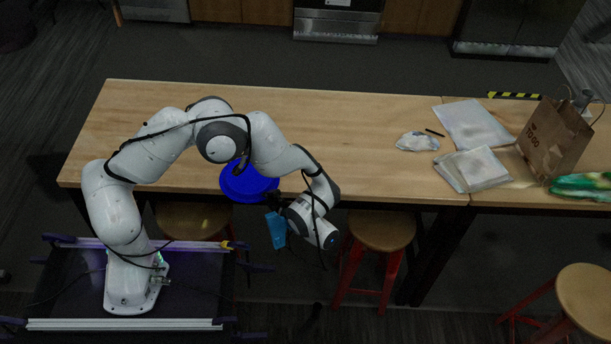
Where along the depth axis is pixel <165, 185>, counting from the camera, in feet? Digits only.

5.1

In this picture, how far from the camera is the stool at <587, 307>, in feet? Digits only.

5.6

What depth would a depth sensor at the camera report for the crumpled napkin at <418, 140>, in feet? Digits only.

5.7

